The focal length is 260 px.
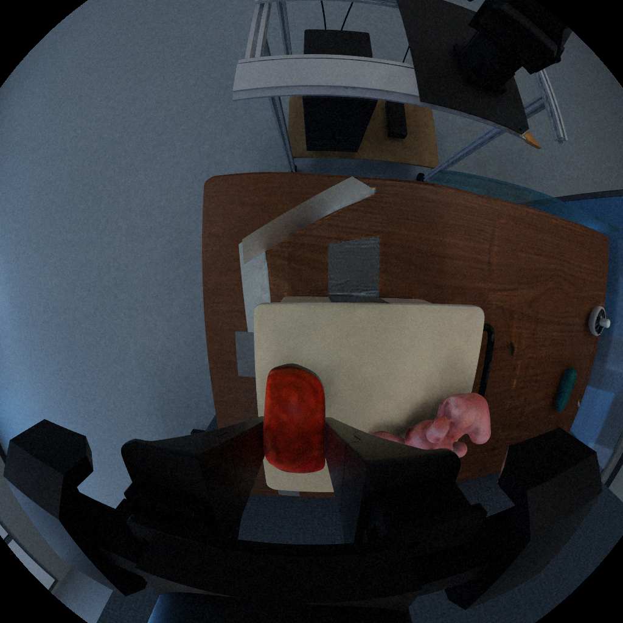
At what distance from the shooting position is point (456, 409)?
0.419 ft

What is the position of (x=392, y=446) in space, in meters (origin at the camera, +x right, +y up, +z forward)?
(0.025, -0.041, 0.070)

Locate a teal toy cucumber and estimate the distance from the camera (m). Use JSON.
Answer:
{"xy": [564, 392], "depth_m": 0.253}

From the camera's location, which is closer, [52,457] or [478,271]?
[52,457]

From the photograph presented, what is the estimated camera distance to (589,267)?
0.236 meters

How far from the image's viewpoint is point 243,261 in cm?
24.5

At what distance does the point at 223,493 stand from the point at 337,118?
2.249ft

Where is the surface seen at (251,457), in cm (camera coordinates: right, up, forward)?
(-2.5, -6.0, 9.6)

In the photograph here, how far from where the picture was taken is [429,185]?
228 millimetres

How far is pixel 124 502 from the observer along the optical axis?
5.2 centimetres

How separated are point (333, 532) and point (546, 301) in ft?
1.307

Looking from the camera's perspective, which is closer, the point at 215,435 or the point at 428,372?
the point at 215,435

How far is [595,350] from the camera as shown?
260 millimetres

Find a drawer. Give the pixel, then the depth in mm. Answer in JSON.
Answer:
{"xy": [482, 384], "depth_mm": 225}

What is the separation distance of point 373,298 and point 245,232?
13.6 cm

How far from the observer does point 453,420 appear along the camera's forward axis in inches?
5.19

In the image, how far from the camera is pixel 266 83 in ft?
0.663

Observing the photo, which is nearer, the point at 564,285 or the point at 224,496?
the point at 224,496

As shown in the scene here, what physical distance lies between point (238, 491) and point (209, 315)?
0.201 meters
